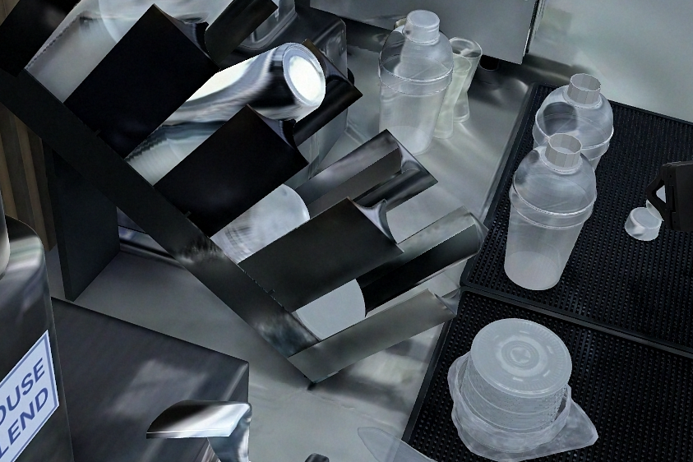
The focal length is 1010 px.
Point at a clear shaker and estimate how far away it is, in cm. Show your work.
Location: (565, 182)
Opposite edges: (508, 192), (581, 228)
Span in the image = √((581 − 508)² + (228 − 192)²) = 81 px
Real span ≈ 8.8 cm
Distance = focal length × real span ÷ span in the image = 1010 × 8.8 ÷ 81 = 109.7 cm
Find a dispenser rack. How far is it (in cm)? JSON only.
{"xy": [101, 126], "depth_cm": 89.7}
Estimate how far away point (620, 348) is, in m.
1.112
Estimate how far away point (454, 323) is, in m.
1.115
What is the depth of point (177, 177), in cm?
90.5
